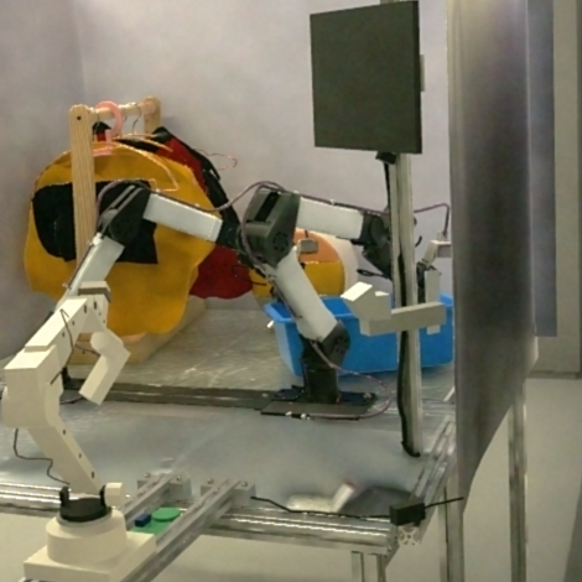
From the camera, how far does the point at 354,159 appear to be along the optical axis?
9.274 ft

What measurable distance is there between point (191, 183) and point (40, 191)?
368mm

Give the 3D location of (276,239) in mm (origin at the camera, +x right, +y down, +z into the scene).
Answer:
(-25, -91, 1966)

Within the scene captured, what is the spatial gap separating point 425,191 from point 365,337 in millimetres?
666

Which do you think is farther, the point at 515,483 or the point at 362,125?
the point at 515,483

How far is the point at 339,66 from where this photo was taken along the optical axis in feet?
5.455

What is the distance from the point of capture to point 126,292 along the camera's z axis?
8.588 ft

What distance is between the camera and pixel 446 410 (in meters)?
2.051

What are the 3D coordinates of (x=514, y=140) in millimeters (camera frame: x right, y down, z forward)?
(487, -328, 2403)

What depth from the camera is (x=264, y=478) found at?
179.2 centimetres

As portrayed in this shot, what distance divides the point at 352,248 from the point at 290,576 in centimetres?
96.4

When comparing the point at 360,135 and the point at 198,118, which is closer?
the point at 360,135

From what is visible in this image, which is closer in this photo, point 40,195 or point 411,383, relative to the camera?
point 411,383

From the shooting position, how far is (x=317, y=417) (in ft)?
6.719

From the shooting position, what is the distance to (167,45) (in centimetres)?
296.2

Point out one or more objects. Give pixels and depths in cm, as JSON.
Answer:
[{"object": "wooden clothes rack", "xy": [79, 146], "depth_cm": 245.6}]

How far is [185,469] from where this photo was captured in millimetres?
1852

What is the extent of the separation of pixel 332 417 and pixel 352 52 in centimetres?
70.9
